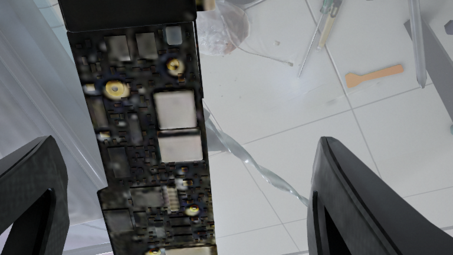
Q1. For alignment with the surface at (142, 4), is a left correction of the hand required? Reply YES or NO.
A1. YES.

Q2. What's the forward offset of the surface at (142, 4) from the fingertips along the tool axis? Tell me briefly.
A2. Roughly 41 mm.

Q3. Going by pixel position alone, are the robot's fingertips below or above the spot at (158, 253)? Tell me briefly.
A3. In the picture, the robot's fingertips are above the spot at (158, 253).

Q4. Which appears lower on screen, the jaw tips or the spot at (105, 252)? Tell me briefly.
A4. In the picture, the spot at (105, 252) appears lower than the jaw tips.

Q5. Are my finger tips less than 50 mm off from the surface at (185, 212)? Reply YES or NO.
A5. NO.

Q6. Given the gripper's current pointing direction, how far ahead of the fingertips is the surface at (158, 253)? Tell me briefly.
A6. Around 29 mm to go.

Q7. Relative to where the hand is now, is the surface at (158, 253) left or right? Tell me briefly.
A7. Hmm, left.

